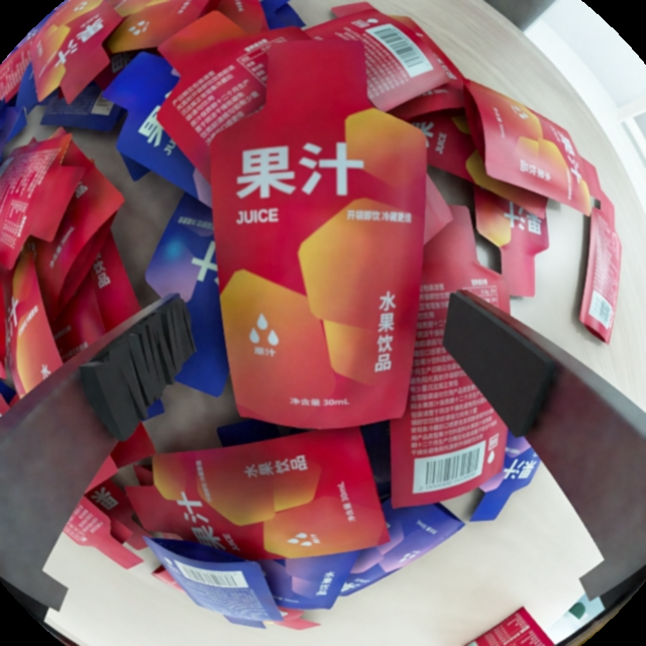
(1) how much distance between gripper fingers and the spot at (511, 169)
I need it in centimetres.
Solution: 11.9cm
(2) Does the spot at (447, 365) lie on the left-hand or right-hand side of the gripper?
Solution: right
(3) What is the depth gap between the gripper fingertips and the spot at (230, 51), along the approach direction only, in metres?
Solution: 0.020m
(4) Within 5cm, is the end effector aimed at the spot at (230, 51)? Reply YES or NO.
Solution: NO
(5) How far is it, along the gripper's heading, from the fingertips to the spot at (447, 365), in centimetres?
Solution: 0.8cm
